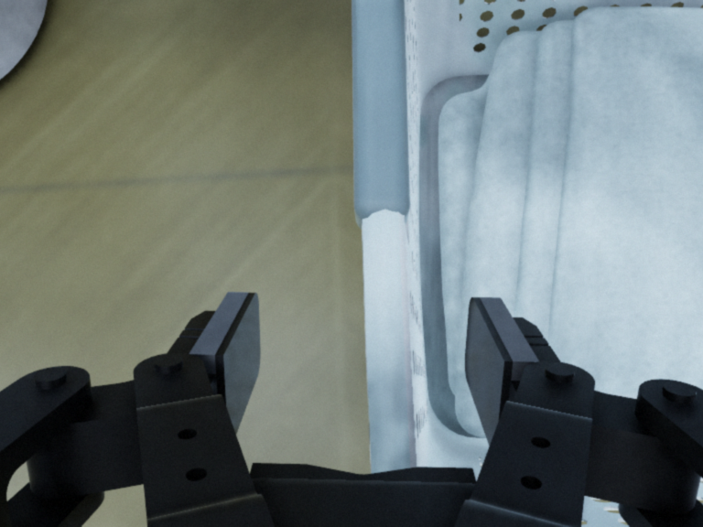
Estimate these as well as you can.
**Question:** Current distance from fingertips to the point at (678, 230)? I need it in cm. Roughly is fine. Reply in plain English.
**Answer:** 18 cm in a straight line.

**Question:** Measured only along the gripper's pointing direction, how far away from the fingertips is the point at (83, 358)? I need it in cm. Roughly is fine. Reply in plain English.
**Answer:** The point at (83, 358) is 16 cm ahead.

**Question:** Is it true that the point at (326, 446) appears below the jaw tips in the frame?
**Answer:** Yes.

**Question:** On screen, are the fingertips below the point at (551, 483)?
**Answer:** No.

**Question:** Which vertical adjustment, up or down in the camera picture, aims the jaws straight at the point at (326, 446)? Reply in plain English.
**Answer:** Down, in the camera frame.

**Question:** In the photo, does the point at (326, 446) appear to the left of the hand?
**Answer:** Yes.

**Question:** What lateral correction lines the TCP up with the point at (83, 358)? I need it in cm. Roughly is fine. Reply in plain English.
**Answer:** Approximately 15 cm to the left.

